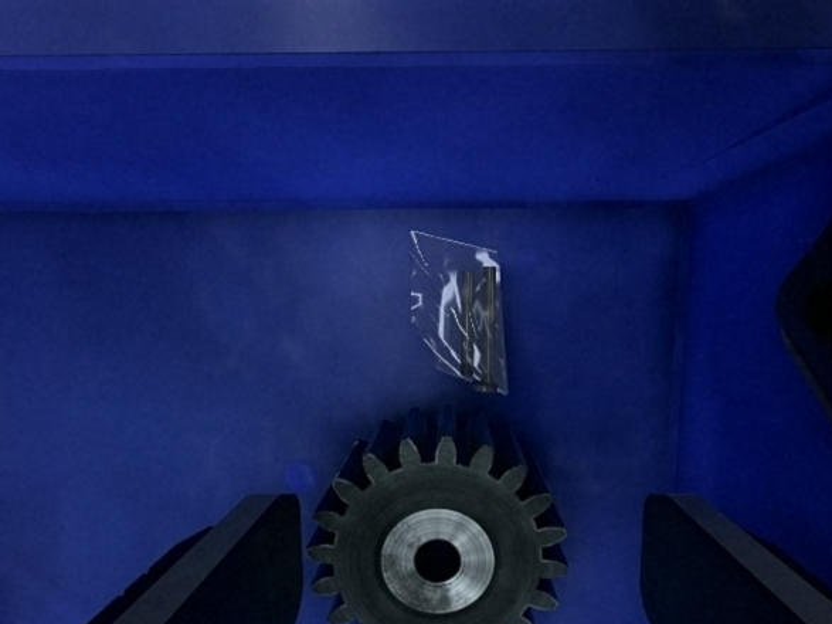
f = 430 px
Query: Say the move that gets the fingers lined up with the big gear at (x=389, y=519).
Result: 1.5 cm left; 0.0 cm up
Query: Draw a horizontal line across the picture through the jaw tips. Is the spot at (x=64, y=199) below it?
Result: no
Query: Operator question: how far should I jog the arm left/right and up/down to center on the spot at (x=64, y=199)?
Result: 8.5 cm left; 6.2 cm up
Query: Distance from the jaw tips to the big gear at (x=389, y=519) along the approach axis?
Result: 1.1 cm
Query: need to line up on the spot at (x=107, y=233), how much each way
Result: 8.1 cm left; 5.6 cm up
